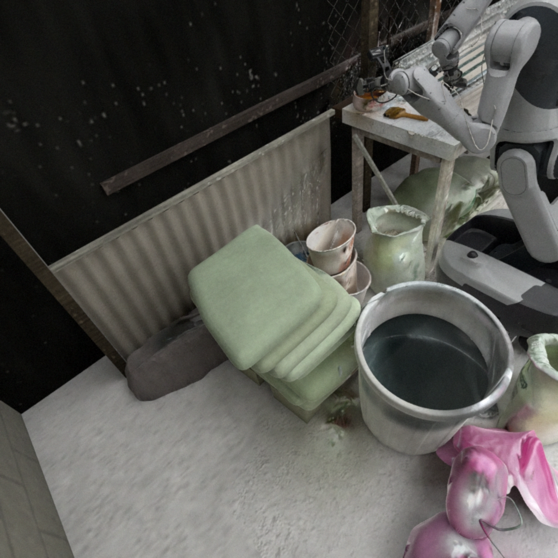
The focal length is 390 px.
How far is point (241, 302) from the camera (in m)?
1.32
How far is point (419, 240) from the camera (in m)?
1.89
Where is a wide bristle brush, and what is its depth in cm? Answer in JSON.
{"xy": [395, 111], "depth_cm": 189.4}
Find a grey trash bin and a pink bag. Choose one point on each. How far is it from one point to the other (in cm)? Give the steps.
Grey trash bin: at (415, 332), depth: about 152.4 cm
Pink bag: at (516, 455), depth: about 135.5 cm
Difference across the image: about 50.1 cm
Depth difference = 152.4 - 135.5 = 16.9 cm
Total distance = sqrt(difference across the image^2 + depth difference^2) = sqrt(50.1^2 + 16.9^2) = 52.9 cm
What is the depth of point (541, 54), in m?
1.23
